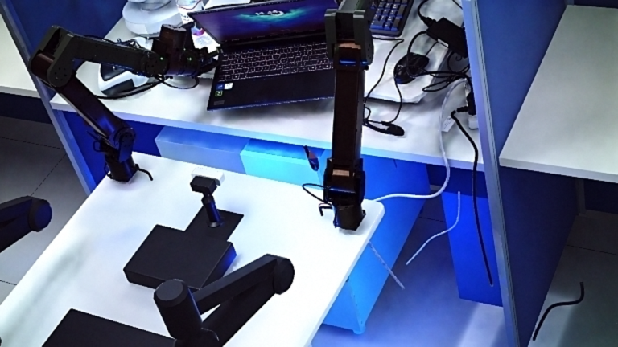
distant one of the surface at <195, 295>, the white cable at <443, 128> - the white cable at <443, 128>
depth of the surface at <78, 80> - 2.4 m
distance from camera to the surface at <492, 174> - 2.4 m
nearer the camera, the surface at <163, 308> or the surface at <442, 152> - the surface at <163, 308>
